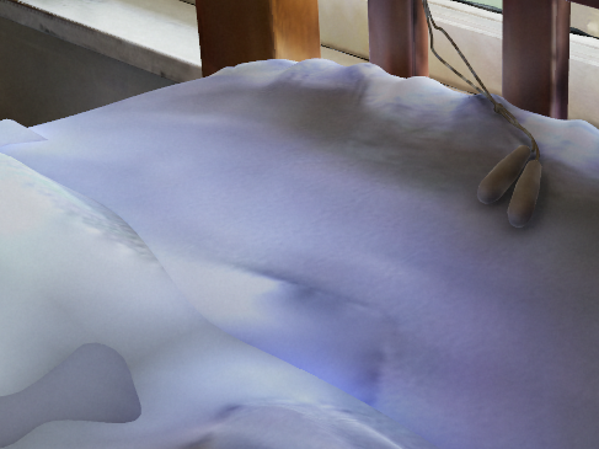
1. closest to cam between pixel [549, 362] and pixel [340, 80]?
Pixel [549, 362].
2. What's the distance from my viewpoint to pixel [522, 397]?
Approximately 49.1 cm.
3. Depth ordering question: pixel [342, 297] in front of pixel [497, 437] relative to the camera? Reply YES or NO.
NO.
